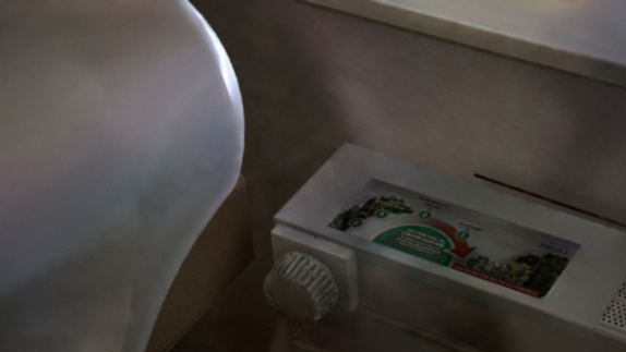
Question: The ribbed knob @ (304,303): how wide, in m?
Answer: 0.06

